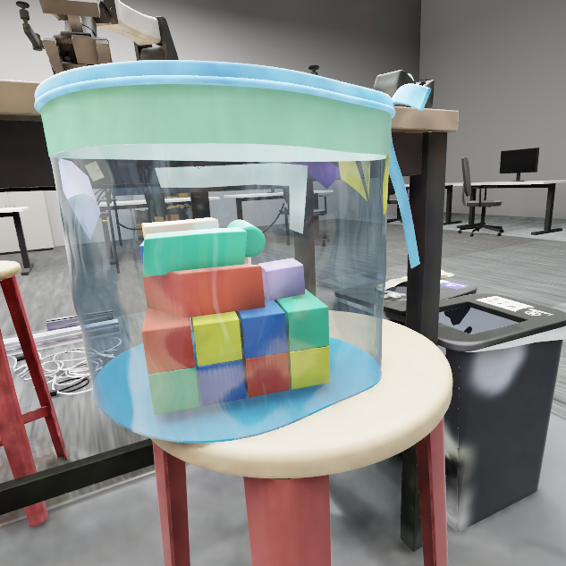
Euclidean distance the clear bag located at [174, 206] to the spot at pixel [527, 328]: 35.3 inches.
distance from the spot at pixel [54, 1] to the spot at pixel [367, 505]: 52.1 inches.
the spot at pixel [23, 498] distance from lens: 31.8 inches.
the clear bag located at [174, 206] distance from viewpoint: 10.4 inches.
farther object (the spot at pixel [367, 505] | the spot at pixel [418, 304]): The spot at pixel [367, 505].
